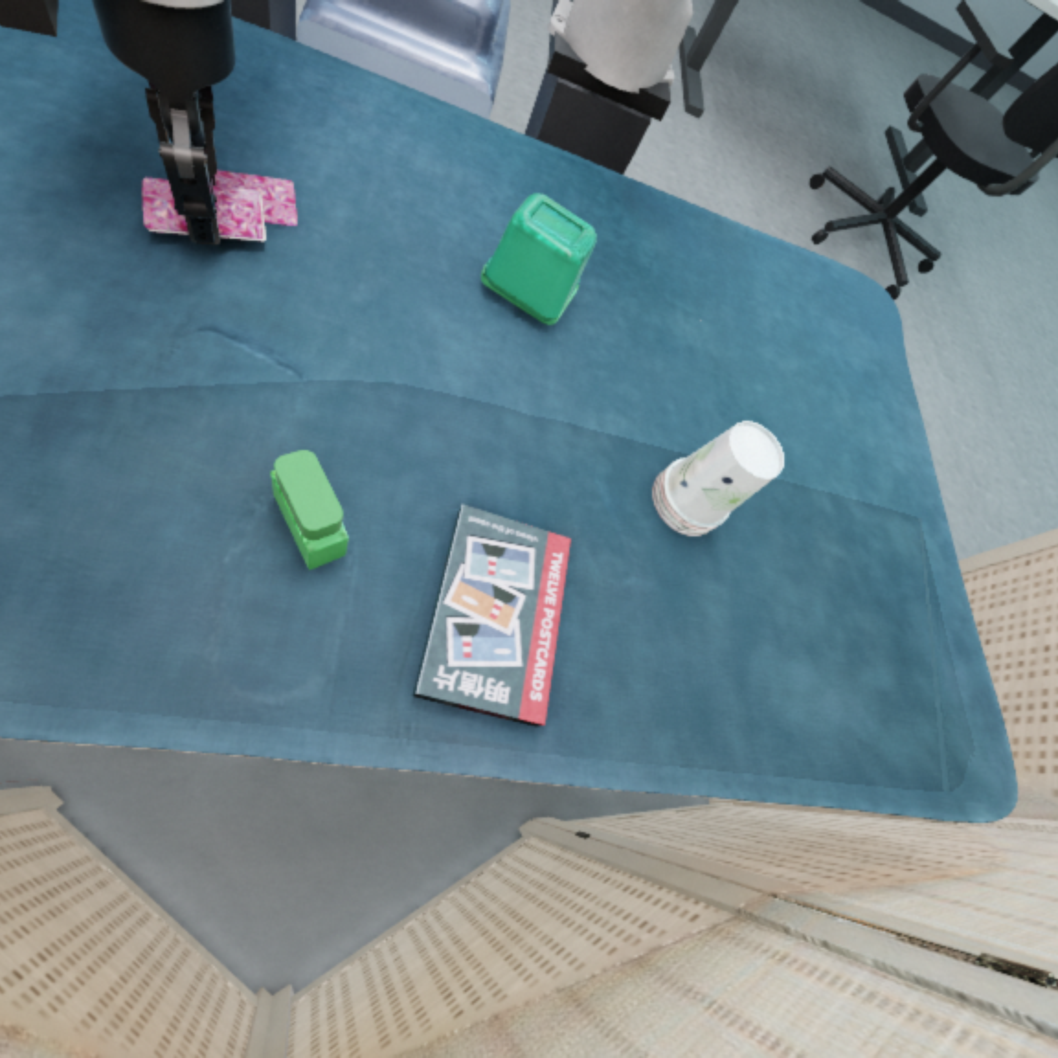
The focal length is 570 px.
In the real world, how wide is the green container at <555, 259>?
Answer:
Around 88mm
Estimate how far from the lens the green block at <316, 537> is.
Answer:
Around 375mm
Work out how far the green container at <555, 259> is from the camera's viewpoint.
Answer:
Around 518mm
